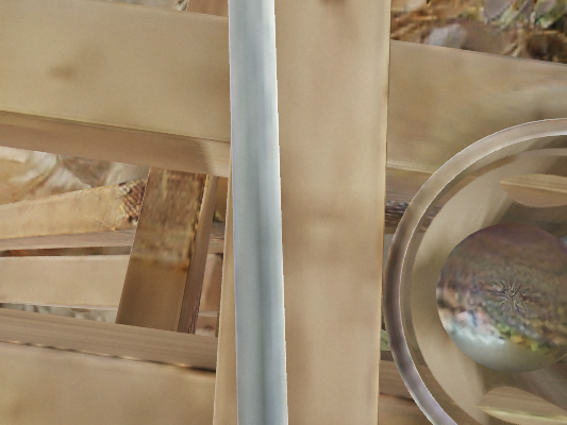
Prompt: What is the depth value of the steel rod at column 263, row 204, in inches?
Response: Approximately 3.8 in.

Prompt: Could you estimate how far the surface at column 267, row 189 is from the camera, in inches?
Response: 3.9 in from the camera.

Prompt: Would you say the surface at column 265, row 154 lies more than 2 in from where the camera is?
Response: Yes.

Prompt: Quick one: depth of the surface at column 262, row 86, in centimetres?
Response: It's 10.0 cm away.

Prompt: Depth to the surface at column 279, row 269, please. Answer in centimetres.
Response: 9.8 cm from the camera.

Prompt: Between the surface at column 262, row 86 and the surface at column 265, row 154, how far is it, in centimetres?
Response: Somewhere around 1.0 cm.

